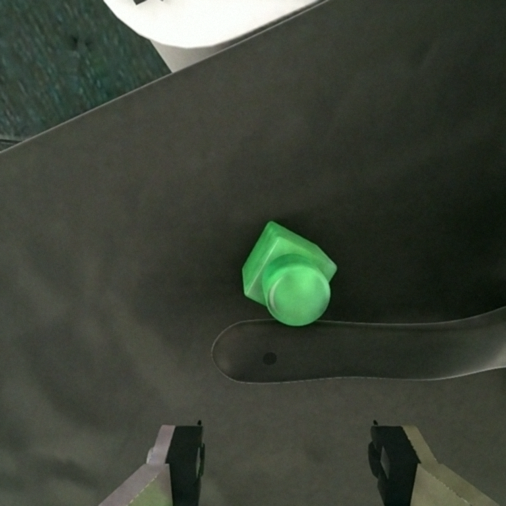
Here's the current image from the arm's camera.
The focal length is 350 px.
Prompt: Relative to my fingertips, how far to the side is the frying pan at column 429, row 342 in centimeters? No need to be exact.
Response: right 7 centimeters

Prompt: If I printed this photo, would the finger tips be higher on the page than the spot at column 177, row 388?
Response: no

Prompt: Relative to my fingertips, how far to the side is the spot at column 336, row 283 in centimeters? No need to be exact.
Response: right 3 centimeters

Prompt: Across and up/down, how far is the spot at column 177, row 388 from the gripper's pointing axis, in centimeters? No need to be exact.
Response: left 6 centimeters and down 4 centimeters

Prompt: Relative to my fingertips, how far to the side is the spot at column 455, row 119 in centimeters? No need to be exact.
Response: right 9 centimeters

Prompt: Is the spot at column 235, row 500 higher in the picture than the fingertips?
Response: no

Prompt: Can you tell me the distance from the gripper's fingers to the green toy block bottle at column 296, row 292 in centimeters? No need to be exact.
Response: approximately 5 centimeters

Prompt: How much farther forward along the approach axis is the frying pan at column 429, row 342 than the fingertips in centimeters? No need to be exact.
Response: approximately 4 centimeters

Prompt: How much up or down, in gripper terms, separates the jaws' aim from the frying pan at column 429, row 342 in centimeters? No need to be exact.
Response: up 2 centimeters

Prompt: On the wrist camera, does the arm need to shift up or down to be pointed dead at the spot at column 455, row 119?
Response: up

